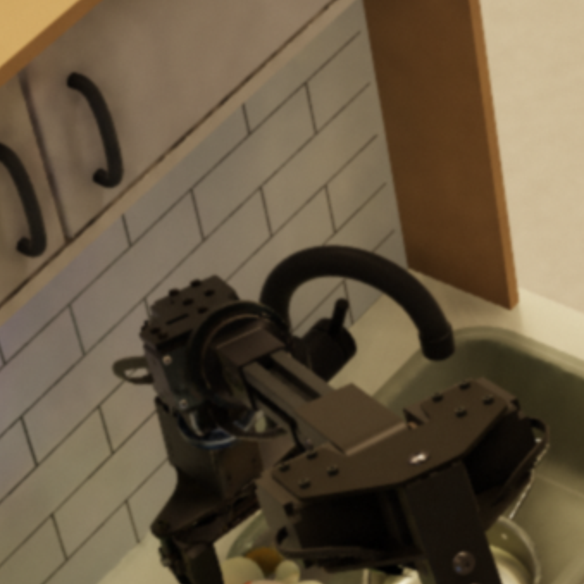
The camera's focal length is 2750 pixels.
depth at the spot at pixel (x=52, y=93) (metres) = 1.22
depth of the spot at pixel (x=11, y=248) (metres) = 1.23
the spot at pixel (x=481, y=93)/the spot at pixel (x=0, y=188) closer to camera = spot at pixel (x=0, y=188)
the spot at pixel (x=491, y=252) camera range (metres) = 1.59
the spot at pixel (x=388, y=385) or the spot at pixel (x=371, y=453) in front = spot at pixel (x=371, y=453)
3D distance between the spot at pixel (x=388, y=385) and the spot at pixel (x=11, y=248) (metres) = 0.39
